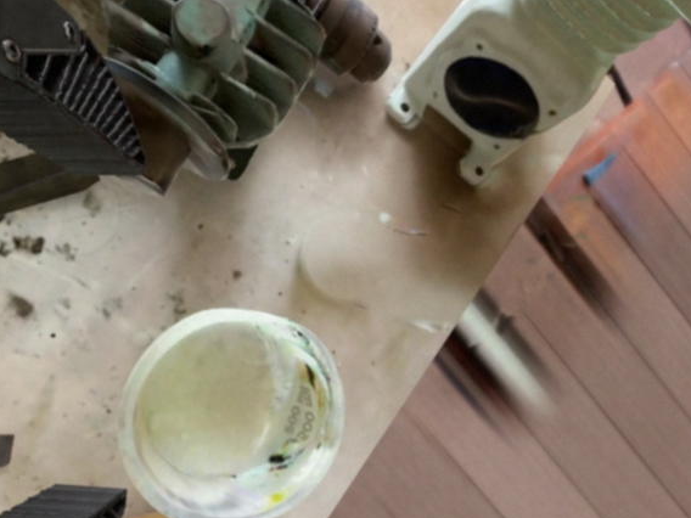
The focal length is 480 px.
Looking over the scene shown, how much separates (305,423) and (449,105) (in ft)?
0.915

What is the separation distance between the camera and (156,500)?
18.6 centimetres

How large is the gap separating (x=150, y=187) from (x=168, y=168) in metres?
0.015

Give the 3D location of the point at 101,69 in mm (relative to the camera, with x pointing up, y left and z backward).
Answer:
(54, 71, -141)

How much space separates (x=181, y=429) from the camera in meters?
0.234

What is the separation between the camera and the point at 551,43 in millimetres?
309

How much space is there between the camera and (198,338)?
9.54 inches

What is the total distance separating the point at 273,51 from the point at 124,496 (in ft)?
0.791

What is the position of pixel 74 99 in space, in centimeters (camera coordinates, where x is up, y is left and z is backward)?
(4.2, 7.1, -12.8)

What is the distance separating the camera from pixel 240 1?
0.866 feet

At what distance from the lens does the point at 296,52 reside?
0.278 metres

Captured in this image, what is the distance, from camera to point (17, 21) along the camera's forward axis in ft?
0.354

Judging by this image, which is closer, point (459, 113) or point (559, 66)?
point (559, 66)

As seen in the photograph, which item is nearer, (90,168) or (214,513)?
(90,168)

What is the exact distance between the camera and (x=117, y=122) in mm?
150

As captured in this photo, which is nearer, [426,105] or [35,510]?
[35,510]

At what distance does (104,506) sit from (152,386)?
0.318 ft

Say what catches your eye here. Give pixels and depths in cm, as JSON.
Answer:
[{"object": "pale yellow plastic cup", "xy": [274, 400], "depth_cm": 25.2}]
